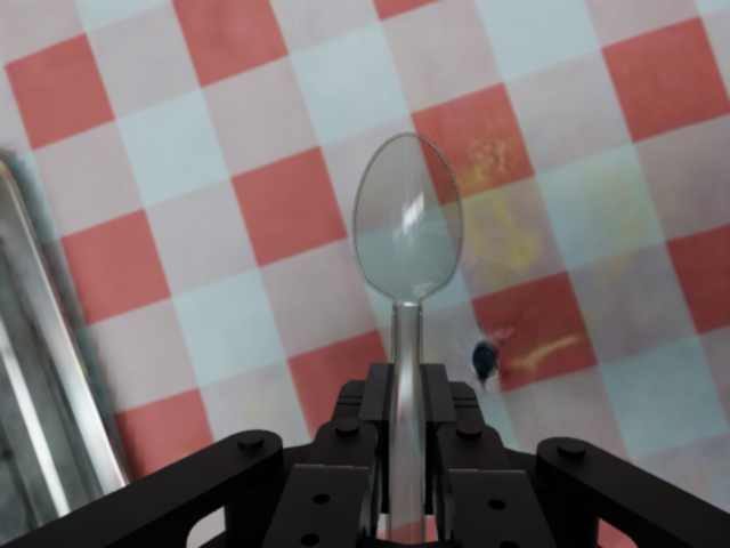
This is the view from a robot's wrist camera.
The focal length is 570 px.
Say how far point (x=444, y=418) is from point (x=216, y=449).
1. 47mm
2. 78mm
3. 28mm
1
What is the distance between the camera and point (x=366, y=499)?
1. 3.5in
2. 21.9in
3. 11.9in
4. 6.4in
1
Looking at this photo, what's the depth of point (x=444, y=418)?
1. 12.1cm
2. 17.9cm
1
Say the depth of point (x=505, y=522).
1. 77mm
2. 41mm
1
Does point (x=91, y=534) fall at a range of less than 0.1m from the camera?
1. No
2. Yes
2
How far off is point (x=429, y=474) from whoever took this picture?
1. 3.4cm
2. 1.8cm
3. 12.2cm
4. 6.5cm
3
